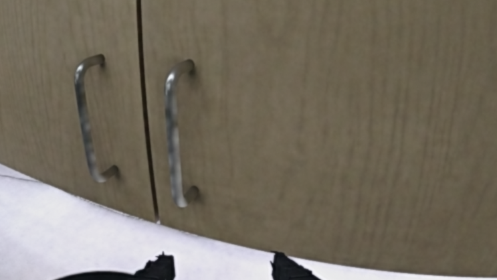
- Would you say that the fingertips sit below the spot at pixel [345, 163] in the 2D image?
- yes
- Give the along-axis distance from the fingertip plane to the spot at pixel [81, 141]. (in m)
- 0.158 m
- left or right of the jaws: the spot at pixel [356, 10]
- right
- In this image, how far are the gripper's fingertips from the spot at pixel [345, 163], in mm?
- 111 mm
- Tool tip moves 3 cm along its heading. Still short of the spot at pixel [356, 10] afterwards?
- yes
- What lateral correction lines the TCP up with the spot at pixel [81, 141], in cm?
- left by 13.1 cm
